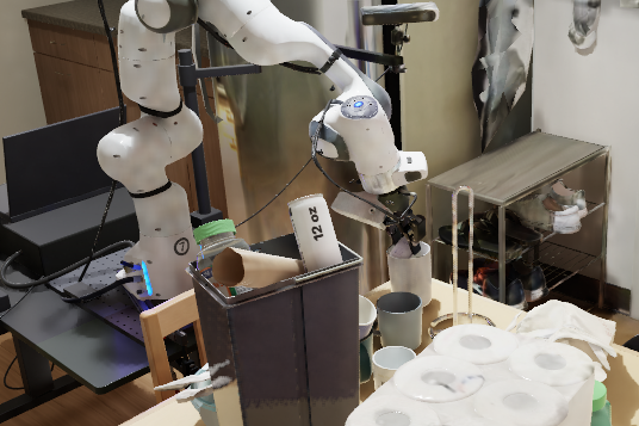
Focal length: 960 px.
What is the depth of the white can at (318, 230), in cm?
142.8
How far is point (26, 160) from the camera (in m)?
2.306
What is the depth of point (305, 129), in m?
3.059
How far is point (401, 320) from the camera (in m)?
1.793
